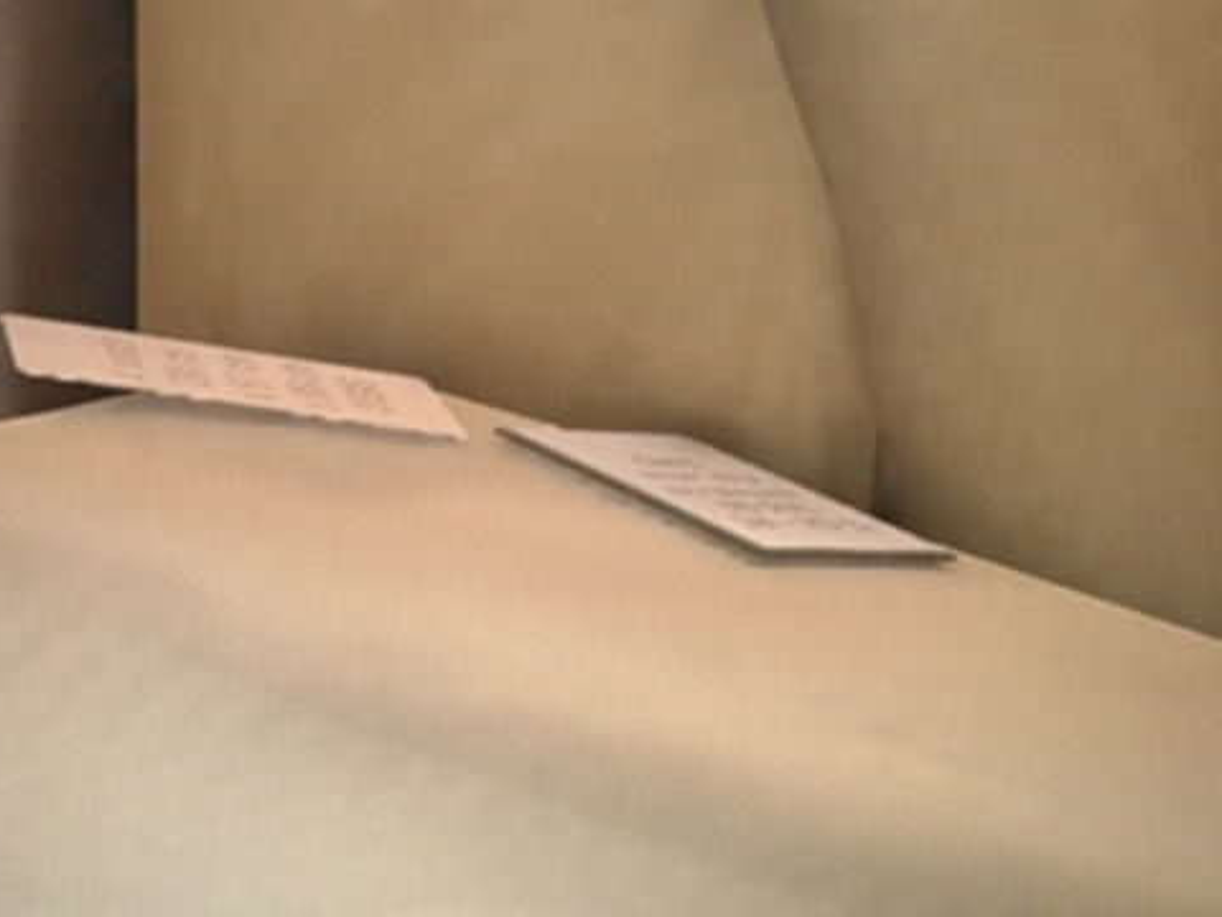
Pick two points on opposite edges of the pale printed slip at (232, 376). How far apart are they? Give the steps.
Actual size ≈ 9.5 cm
Opposite edges: (7, 342), (448, 410)
Apparent size = √((448 - 7)² + (410 - 342)²) = 446 px
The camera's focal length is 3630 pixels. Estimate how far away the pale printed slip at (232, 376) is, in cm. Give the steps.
Depth = focal length · actual size / apparent size = 3630 · 9.5 / 446 = 77.3 cm
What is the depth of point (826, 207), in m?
0.766
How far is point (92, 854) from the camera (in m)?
0.619
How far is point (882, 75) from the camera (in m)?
0.730
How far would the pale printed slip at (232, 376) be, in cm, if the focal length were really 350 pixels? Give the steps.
Depth = focal length · actual size / apparent size = 350 · 9.5 / 446 = 7.5 cm
